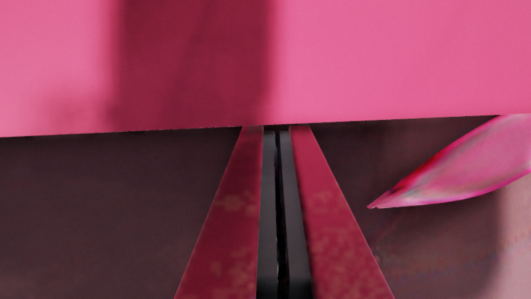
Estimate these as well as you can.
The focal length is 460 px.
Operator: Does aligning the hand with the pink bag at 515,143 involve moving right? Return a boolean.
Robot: True
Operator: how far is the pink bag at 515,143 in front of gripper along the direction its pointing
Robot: Around 0.032 m.
